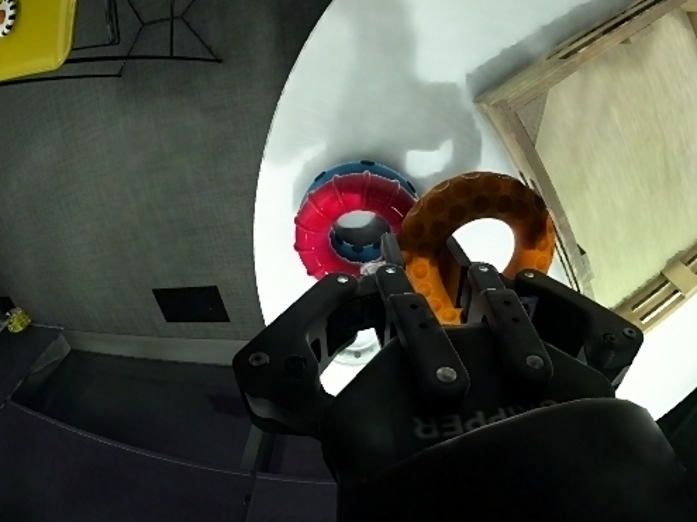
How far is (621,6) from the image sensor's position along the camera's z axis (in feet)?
0.524

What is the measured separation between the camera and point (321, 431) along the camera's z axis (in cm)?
7.2

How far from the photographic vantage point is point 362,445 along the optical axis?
0.065 metres

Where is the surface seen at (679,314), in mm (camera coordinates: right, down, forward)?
(475, 76, 314)

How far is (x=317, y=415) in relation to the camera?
7.9 centimetres

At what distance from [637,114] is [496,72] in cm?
14.8

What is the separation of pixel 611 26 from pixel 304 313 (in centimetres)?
27.8

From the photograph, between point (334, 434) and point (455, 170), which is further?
point (455, 170)

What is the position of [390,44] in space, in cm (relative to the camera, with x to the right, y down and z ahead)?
(3.0, -15.5, 20.6)

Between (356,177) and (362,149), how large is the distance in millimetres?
49

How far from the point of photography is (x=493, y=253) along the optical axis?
28.6 cm

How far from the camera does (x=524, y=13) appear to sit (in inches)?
7.17

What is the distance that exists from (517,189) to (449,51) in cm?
13.5

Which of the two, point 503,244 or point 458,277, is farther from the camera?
point 503,244

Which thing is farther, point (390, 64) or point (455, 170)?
point (455, 170)

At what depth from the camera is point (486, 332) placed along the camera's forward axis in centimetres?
9.7

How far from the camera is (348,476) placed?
0.058 m
